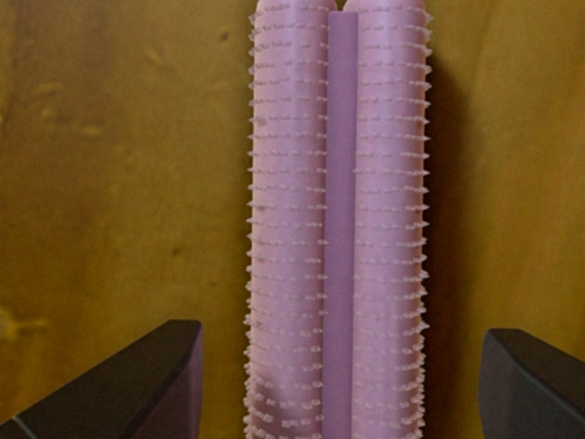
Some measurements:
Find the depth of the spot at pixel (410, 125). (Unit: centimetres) 11.7 cm
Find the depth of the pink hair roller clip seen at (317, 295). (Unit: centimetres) 11.9 cm
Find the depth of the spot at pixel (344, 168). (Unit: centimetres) 12.0 cm
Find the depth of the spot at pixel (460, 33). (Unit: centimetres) 14.0 cm
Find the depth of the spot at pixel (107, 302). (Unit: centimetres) 14.2 cm
